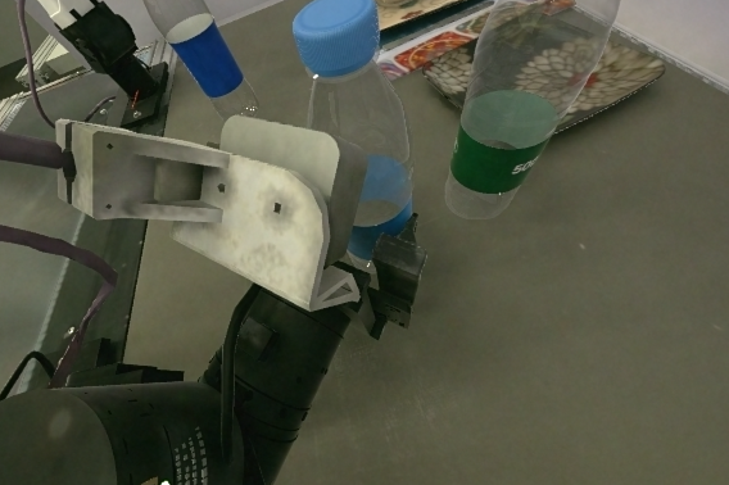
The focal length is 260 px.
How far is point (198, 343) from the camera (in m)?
0.279
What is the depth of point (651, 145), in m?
0.271
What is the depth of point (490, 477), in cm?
18.3
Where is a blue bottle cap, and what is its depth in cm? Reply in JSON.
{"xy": [333, 46], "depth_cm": 9.3}
